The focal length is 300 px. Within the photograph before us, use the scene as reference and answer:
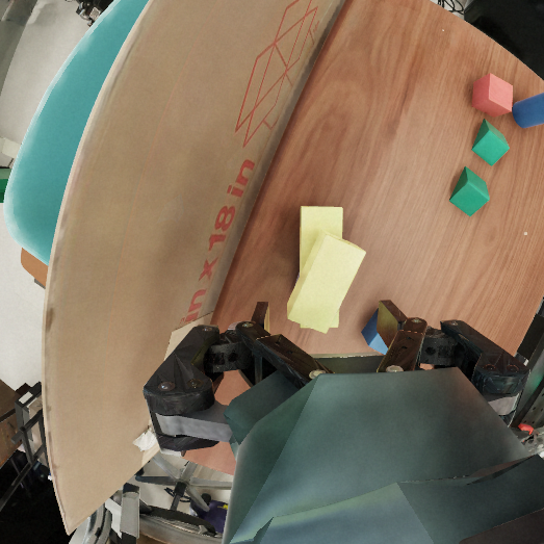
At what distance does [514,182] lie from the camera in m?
0.231

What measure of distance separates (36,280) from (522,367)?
64.9 cm

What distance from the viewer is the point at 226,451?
31.7cm

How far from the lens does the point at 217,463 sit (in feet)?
1.060

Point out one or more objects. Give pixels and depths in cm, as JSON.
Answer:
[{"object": "green triangular block", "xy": [473, 185], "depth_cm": 21.7}, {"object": "long yellow block", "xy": [308, 221], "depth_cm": 20.8}, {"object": "blue cylinder", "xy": [528, 114], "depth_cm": 19.0}]

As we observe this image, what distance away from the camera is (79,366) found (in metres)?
0.150

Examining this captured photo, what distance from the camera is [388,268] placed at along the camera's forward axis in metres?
0.258

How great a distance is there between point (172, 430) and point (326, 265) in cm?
13.0

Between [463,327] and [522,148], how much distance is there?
24.7cm

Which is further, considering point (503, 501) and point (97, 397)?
point (97, 397)

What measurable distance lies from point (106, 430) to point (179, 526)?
0.900m

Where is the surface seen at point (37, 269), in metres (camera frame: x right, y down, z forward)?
(-0.413, 0.004, 0.429)

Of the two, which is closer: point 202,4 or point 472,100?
point 202,4

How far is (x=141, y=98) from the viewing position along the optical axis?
11.1 cm

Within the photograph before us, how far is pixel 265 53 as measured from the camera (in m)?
0.178

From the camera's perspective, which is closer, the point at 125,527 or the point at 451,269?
the point at 451,269

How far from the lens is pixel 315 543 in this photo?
0.028 m

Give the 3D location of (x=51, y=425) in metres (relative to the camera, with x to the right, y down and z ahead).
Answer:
(-0.135, 0.095, 0.136)
